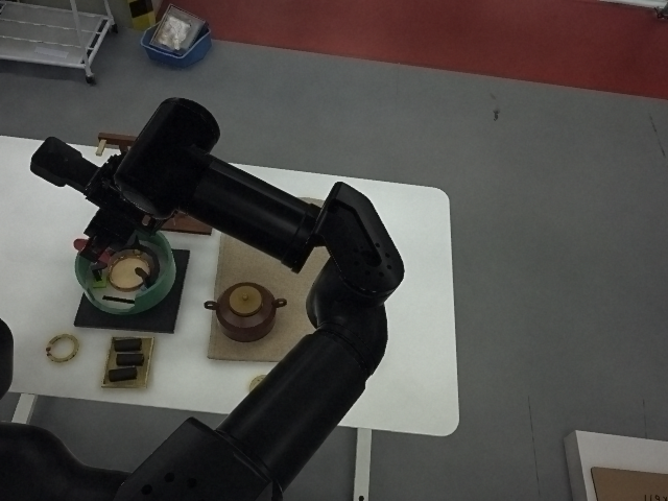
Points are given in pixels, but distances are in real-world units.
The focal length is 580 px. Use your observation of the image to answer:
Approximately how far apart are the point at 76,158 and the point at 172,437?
0.443 m

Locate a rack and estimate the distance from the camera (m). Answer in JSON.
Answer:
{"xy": [77, 22], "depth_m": 2.402}

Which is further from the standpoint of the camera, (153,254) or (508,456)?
(508,456)

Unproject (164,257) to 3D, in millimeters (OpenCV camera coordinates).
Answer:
(-341, 14, 1169)

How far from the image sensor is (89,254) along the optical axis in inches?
34.52

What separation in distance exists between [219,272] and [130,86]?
5.807 ft

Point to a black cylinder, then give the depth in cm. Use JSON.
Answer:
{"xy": [134, 343], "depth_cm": 108.9}

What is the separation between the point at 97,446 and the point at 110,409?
11.4 centimetres

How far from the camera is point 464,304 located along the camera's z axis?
2.154 m

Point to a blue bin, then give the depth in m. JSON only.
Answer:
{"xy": [184, 64], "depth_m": 2.711}

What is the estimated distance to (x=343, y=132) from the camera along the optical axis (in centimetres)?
259.9

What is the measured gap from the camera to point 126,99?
8.500ft

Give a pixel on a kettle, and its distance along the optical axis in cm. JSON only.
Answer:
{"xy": [238, 312], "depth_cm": 108.2}

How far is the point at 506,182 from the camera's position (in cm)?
251.8

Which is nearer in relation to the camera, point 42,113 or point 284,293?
point 284,293

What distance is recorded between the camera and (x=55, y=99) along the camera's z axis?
2552mm

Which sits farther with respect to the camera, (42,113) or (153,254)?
(42,113)

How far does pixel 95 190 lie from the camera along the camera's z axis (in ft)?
2.451

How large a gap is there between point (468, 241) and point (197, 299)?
55.17 inches

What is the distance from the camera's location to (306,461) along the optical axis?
1.750 feet

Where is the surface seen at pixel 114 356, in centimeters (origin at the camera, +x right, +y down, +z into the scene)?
(-41.3, 19.9, 109.5)
